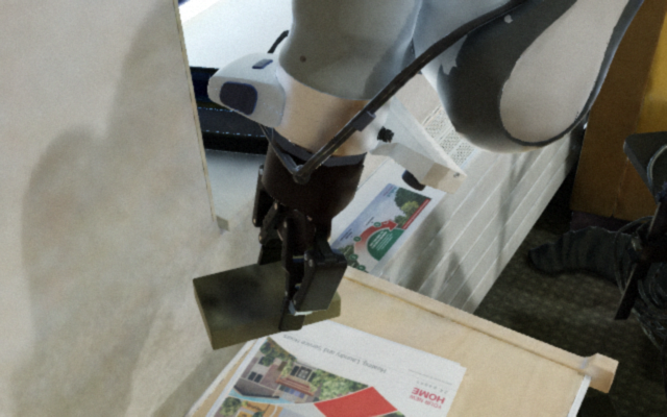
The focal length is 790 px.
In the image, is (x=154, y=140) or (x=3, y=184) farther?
(x=154, y=140)

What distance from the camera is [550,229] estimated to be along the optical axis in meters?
2.046

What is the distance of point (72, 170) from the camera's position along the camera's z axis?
0.713 m

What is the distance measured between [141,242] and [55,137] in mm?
181

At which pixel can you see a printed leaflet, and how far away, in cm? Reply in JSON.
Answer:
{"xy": [381, 225], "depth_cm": 115.7}

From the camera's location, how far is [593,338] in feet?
5.801

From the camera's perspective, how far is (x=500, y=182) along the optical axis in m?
1.463

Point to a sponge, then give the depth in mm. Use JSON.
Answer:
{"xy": [230, 308], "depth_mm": 661}

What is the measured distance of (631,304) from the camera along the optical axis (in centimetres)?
108.5

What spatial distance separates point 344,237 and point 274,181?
0.552 metres

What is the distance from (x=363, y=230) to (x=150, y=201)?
0.406 metres

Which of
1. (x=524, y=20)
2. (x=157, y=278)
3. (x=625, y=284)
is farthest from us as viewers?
(x=625, y=284)

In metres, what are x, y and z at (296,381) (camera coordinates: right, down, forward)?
(-0.039, 0.183, 0.837)

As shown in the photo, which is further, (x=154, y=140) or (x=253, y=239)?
(x=253, y=239)

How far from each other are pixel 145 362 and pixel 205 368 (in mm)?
134

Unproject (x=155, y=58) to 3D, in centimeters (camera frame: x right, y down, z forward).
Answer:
(-17.0, -14.3, 75.5)

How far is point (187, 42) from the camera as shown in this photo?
4.084 ft

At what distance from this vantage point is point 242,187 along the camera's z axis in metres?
0.970

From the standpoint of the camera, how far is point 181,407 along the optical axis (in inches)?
39.86
